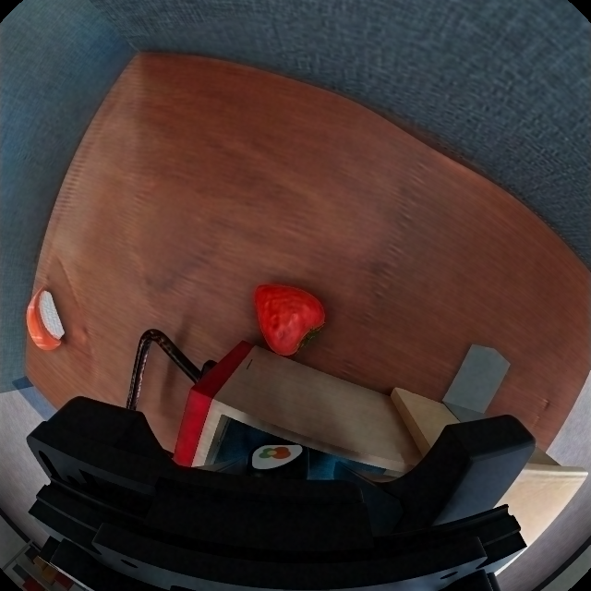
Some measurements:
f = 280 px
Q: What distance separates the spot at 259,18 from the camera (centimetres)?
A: 11.5 centimetres
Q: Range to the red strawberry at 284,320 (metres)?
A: 0.152 metres
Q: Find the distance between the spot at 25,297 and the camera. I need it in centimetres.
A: 23.4 centimetres
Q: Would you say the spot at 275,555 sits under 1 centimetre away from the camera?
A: no
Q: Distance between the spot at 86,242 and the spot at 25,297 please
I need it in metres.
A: 0.167 metres
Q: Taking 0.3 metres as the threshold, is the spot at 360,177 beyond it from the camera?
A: no
